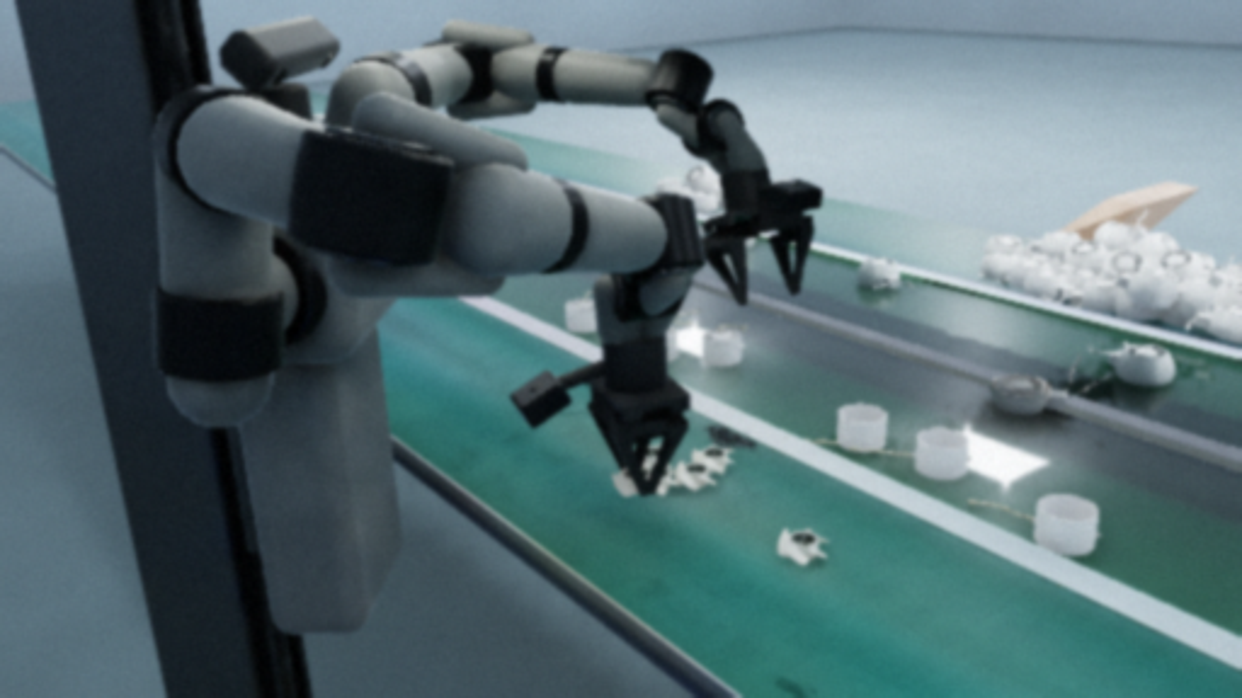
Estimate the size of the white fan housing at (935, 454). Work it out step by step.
Real span: about 5.4 cm
Opposite edges: (912, 454), (967, 454)
Span in the image = 967 - 912 = 55 px
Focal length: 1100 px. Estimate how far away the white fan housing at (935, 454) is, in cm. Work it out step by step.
Distance from the camera = focal length * real span / span in the image = 1100 * 5.4 / 55 = 108.0 cm
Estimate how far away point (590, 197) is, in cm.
72.9
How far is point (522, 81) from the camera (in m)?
1.278
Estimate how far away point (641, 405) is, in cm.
91.9
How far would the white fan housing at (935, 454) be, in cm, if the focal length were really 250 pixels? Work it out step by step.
Distance from the camera = focal length * real span / span in the image = 250 * 5.4 / 55 = 24.5 cm
